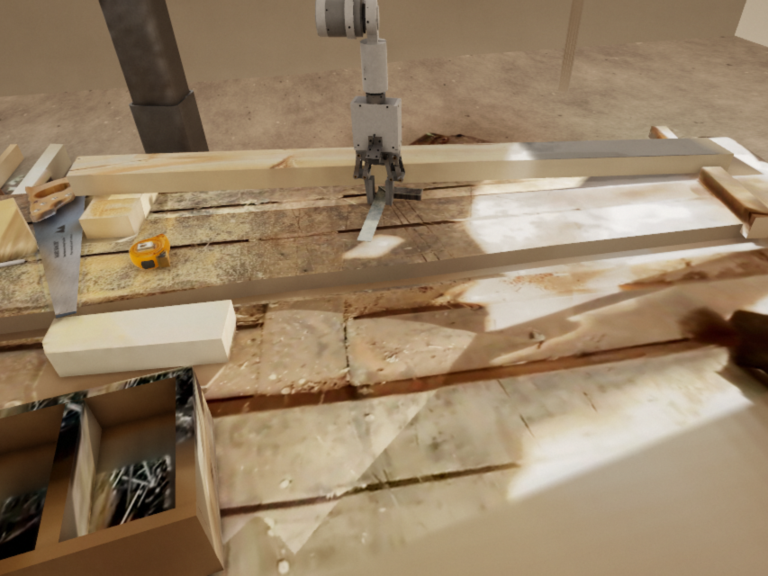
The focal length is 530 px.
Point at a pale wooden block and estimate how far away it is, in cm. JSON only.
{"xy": [100, 223], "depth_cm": 105.3}
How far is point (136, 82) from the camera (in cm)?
142.8
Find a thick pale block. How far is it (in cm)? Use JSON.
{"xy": [93, 338], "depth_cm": 81.6}
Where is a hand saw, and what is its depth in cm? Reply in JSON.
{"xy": [62, 270], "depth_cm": 95.5}
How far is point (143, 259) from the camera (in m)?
0.97
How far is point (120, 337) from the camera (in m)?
0.82
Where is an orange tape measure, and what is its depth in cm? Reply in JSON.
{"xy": [146, 259], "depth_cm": 96.7}
